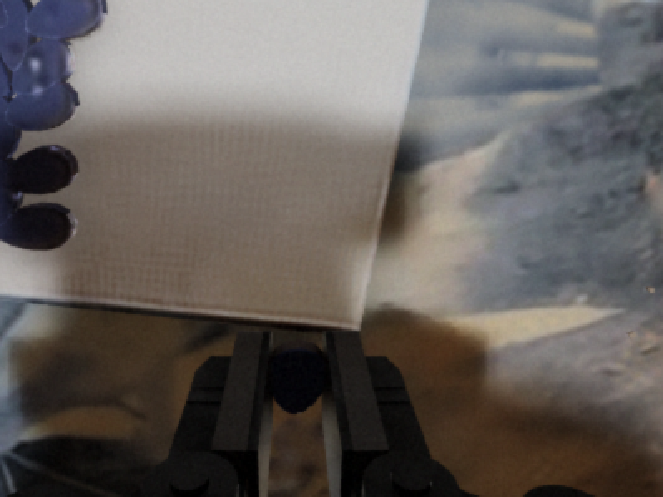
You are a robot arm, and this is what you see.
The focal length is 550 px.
Query: In this picture, how far from the camera is the point at (42, 2) in cm?
Result: 11.4
Query: In this picture, how far from the camera is the point at (208, 437) in cm?
Result: 8.4
Query: In this picture, how far from the camera is the blue petal flower near (40, 68) in cm?
Result: 11.9
Query: In this picture, how far from the camera is the point at (37, 291) in cm?
Result: 14.2
Query: In this picture, how far from the camera is the point at (137, 113) in cm?
Result: 12.9
